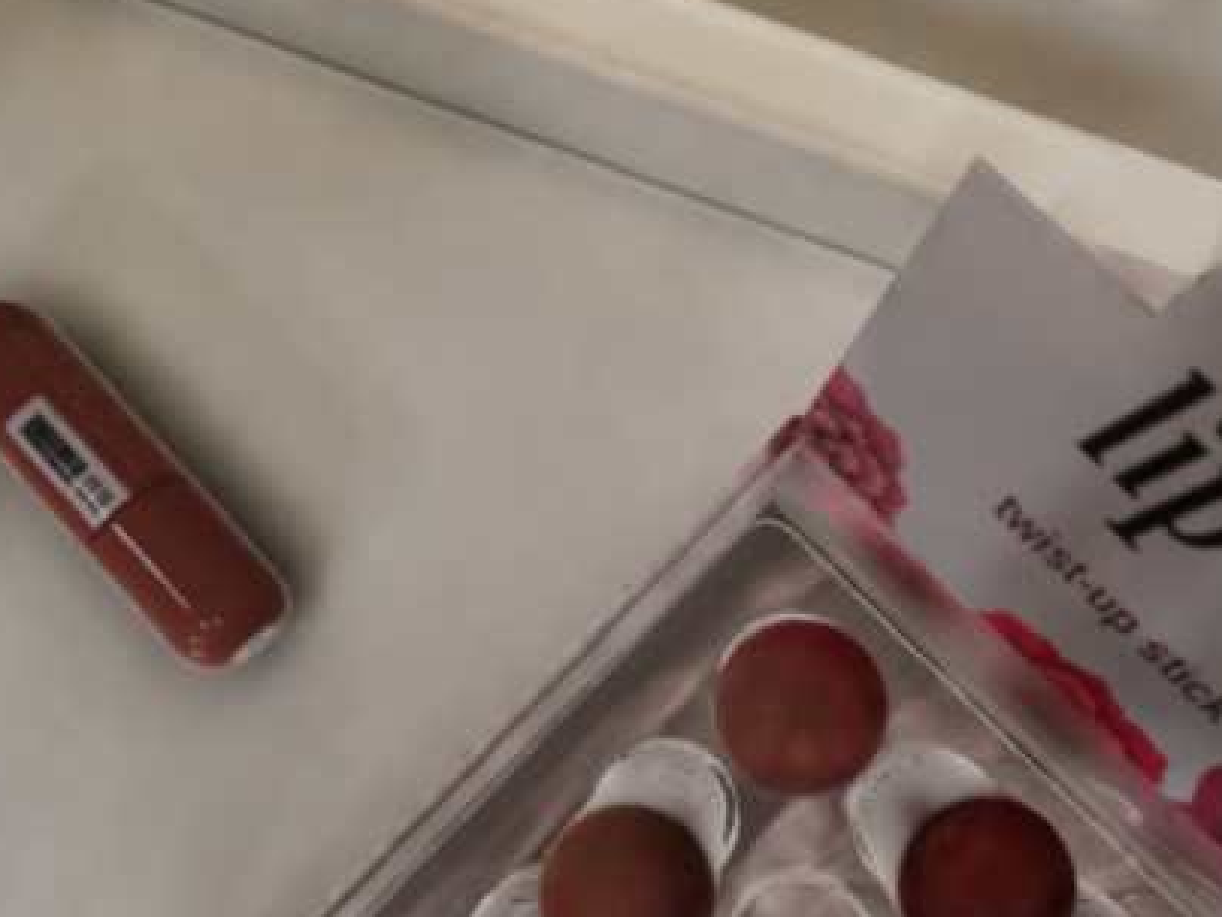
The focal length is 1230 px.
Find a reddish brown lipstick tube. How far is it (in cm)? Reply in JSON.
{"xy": [222, 597], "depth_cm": 20.8}
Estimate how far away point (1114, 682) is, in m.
0.126
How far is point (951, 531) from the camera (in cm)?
12.8
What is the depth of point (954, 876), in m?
0.142
